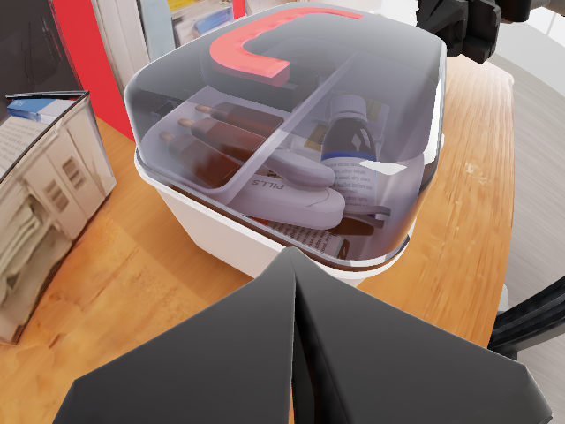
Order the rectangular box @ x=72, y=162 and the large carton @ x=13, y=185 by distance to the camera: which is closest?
The large carton.

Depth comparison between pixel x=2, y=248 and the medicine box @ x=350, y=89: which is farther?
Pixel x=2, y=248.

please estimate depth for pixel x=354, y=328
Approximately 3.0 centimetres.

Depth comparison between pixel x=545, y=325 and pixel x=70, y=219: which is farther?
Pixel x=545, y=325.

